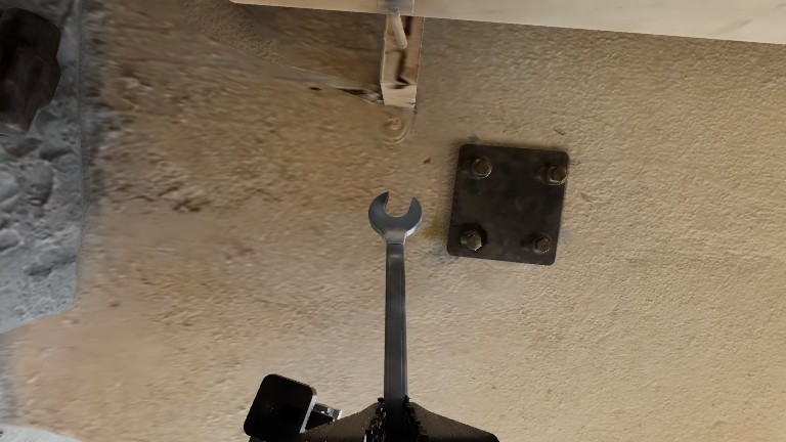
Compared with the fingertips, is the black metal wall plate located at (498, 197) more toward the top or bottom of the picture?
top
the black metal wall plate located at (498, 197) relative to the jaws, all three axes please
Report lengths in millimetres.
107 right, 117 up, 184 forward
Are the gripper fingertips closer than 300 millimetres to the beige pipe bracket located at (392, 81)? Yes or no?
yes
